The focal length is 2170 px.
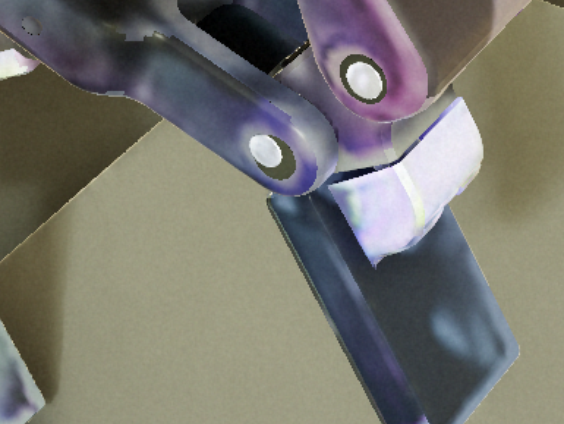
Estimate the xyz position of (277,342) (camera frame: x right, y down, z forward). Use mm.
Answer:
(-1, 21, 357)

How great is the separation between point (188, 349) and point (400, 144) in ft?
0.38

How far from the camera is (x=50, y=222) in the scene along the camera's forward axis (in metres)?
0.38

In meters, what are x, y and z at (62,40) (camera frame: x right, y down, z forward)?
(-0.025, -0.020, 0.249)

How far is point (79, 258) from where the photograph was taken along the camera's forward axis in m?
0.37

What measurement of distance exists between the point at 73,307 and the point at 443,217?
10.9cm

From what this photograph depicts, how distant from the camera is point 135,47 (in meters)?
0.25

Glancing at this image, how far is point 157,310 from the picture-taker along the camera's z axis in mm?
362

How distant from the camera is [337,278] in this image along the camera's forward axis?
0.840 feet

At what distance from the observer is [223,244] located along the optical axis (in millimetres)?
376

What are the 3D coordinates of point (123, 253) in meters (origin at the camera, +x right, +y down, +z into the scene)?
(-0.027, 0.007, 0.373)

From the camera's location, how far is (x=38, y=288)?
0.36 metres

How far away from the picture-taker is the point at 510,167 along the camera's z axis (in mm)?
396

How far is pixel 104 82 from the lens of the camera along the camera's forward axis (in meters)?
0.25

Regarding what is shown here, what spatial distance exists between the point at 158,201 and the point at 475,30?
15.7 cm

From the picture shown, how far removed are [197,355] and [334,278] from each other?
0.10 meters

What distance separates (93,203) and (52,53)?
0.437ft

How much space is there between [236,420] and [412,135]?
4.17 inches
